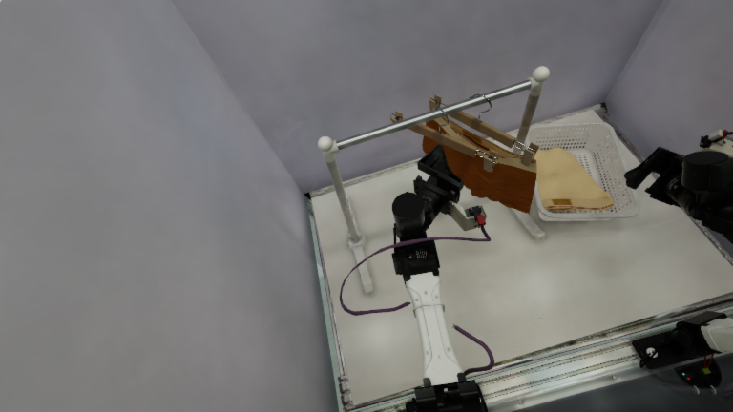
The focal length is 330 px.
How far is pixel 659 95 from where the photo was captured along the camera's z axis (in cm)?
102.2

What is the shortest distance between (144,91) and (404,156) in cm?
89.8

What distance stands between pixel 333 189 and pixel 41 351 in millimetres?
1046

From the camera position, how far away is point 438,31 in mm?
847

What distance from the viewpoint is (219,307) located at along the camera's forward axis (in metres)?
0.515

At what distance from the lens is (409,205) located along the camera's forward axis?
591mm

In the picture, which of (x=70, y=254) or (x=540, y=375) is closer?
(x=70, y=254)

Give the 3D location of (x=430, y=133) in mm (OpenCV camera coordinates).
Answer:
(152, -173, 777)

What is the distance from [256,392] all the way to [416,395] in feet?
0.878

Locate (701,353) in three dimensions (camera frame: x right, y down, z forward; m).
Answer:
(0.776, 0.341, 0.760)

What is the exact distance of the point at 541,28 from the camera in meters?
0.909

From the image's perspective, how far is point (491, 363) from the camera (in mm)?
503

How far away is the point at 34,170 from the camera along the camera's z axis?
294 millimetres

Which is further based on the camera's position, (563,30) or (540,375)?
(563,30)

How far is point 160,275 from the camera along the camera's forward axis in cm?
41.0

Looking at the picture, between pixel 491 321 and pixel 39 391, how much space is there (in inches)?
36.89

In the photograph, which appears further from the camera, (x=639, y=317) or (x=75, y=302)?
(x=639, y=317)
